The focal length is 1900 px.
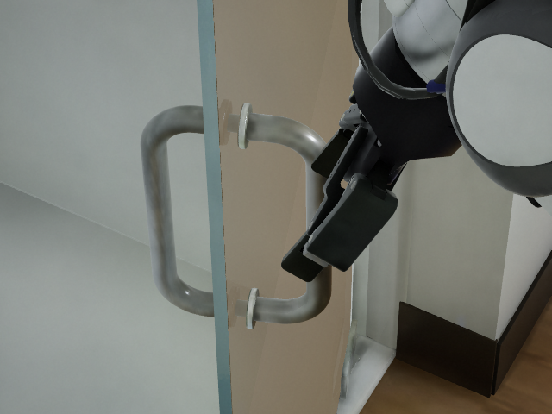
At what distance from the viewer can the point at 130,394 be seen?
2533 mm

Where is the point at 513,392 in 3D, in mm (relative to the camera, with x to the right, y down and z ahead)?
(318, 247, 2538)

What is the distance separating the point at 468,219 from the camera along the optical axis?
90.92 inches

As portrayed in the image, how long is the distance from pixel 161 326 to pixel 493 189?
580 mm

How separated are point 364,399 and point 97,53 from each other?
57.5cm

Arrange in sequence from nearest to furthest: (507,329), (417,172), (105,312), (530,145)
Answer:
(530,145)
(417,172)
(507,329)
(105,312)

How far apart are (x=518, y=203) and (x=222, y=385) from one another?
0.96 m

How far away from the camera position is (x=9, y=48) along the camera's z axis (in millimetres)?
2548

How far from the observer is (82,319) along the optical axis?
103.06 inches

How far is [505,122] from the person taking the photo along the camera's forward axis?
88.8 centimetres

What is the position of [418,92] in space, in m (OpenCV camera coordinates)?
(0.074, -0.059, 0.985)

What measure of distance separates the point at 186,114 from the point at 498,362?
4.172ft

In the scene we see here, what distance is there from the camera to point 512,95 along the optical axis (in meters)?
0.88

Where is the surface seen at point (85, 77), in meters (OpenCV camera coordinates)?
(-0.251, -0.171, 2.504)

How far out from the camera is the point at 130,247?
270.2cm

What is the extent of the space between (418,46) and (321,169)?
0.20 meters

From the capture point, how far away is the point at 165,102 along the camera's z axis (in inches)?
96.64

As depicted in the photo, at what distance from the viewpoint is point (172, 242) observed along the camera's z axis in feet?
4.57

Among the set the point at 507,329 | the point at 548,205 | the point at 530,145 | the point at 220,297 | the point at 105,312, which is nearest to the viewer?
the point at 530,145

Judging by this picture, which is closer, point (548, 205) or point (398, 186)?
point (548, 205)

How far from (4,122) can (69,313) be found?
287 mm

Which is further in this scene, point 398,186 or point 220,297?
point 398,186

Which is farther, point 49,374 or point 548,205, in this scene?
point 49,374
